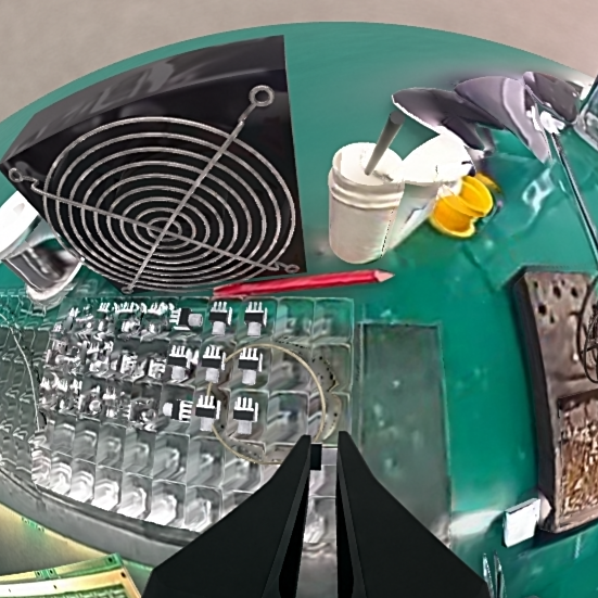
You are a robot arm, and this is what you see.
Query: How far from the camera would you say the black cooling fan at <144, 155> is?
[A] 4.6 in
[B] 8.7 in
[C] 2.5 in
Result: [A]
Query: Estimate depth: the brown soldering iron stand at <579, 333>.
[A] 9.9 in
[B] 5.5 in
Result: [B]
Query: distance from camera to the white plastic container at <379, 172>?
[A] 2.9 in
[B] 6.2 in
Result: [B]
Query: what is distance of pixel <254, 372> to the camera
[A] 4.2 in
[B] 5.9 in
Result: [B]
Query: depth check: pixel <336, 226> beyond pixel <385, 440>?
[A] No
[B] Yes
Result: [B]
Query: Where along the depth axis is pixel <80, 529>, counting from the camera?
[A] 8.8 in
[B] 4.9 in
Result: [B]
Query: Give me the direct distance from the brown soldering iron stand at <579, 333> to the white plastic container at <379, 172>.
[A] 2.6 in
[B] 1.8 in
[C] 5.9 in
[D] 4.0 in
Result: [C]
